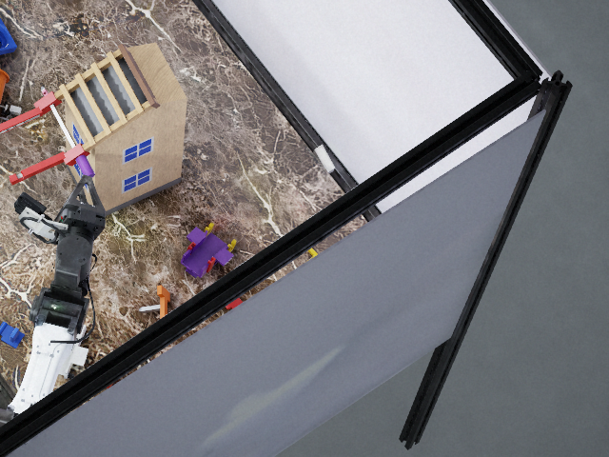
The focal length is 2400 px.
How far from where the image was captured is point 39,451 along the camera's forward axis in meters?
3.25

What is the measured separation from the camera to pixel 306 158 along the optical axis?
4.40m

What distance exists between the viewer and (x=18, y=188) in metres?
4.33

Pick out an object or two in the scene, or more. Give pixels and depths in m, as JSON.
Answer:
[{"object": "house", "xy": [144, 110], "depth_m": 3.975}, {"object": "trough", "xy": [214, 248], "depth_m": 4.302}, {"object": "orange h-shaped bar", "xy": [161, 289], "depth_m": 4.234}]

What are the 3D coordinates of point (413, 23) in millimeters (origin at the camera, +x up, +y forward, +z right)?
(321, 3757, 170)

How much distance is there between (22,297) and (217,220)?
0.38 meters

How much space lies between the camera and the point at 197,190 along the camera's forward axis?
4.36m

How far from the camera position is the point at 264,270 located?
3260 millimetres

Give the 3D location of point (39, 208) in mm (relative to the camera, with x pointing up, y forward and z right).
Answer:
(32, 3914, -432)

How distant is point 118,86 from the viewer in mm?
4018

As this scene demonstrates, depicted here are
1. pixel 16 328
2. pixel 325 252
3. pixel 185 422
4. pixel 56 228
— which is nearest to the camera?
pixel 325 252

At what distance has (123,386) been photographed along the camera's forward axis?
3.24 meters

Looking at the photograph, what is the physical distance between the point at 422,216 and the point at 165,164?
872 mm

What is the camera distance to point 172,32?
14.663ft

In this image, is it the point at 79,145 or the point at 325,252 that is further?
the point at 79,145

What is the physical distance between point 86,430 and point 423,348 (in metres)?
1.09

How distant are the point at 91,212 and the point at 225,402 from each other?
1.454 feet

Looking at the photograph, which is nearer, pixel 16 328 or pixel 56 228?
pixel 56 228
